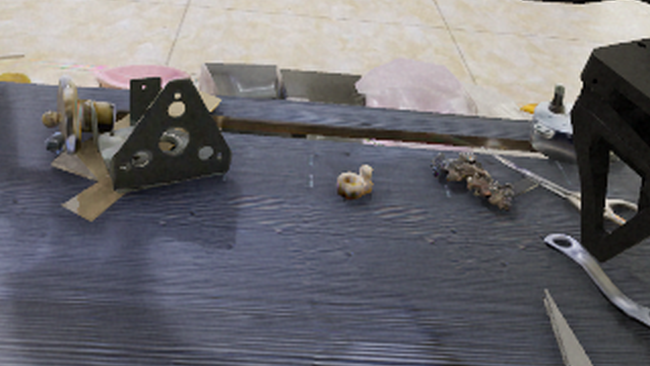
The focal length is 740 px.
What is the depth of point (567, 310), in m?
0.353
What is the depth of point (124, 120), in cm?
45.5
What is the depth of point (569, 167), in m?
0.473
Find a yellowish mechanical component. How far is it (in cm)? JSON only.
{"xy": [80, 120], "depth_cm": 42.1}
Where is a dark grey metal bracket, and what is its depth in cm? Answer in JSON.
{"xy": [175, 163], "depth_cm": 39.9}
